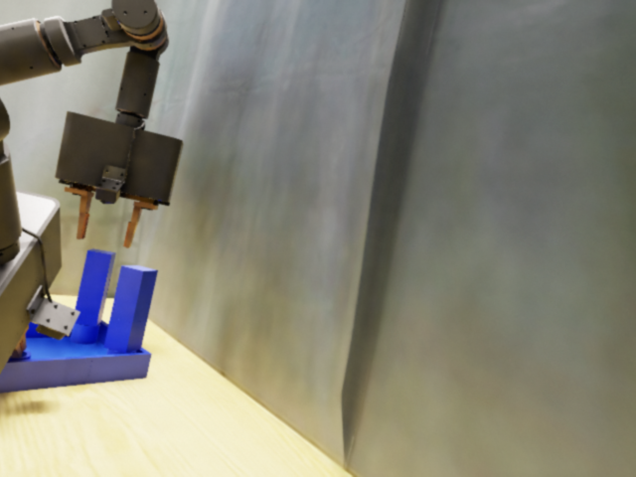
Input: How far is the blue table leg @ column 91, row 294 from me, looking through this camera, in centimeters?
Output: 62 centimeters
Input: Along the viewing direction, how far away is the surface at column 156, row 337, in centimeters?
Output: 73 centimeters
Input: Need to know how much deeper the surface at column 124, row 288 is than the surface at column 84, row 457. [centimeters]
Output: 17 centimeters
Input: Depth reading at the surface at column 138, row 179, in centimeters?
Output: 62 centimeters
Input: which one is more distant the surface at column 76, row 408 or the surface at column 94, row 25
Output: the surface at column 94, row 25
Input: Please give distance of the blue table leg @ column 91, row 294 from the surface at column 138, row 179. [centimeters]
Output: 17 centimeters
